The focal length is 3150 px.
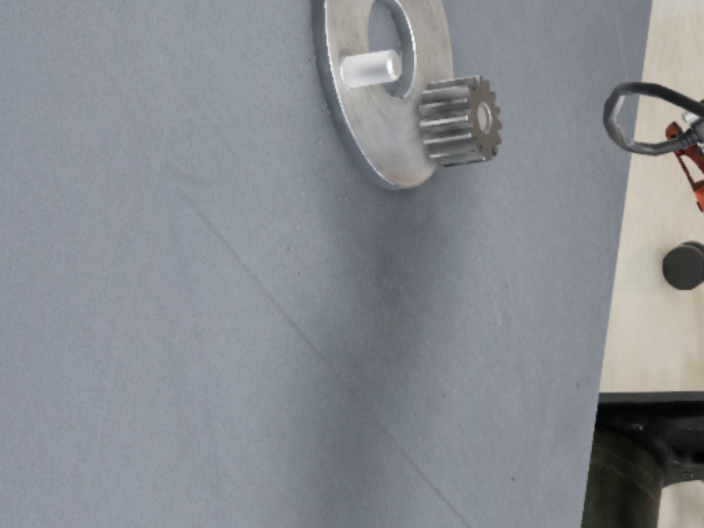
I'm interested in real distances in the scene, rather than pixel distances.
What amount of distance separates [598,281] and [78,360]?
1.805 feet

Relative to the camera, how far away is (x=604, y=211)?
1755mm

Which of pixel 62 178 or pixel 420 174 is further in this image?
pixel 420 174

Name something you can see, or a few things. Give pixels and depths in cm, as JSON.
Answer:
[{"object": "silver carrier plate", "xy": [375, 142], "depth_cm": 148.4}, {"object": "planetary gear", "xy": [451, 114], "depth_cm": 152.6}]

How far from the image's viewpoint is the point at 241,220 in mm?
1374

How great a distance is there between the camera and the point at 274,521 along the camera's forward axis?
53.93 inches

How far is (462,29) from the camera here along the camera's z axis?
1.609 metres

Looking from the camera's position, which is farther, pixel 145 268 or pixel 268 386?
pixel 268 386

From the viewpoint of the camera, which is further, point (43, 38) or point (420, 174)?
point (420, 174)

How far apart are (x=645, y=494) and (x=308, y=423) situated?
0.682 meters

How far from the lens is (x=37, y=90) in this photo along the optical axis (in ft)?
4.058

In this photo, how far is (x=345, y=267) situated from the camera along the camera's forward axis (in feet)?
4.787

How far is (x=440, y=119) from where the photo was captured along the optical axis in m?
1.522

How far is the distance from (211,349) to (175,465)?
6.2cm

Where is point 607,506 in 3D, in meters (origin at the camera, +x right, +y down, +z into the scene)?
(0.164, 0.156, 2.023)

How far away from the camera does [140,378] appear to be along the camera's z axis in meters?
1.282

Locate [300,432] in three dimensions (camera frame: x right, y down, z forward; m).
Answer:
(-0.023, 0.075, 1.401)

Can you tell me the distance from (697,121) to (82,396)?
0.296 m
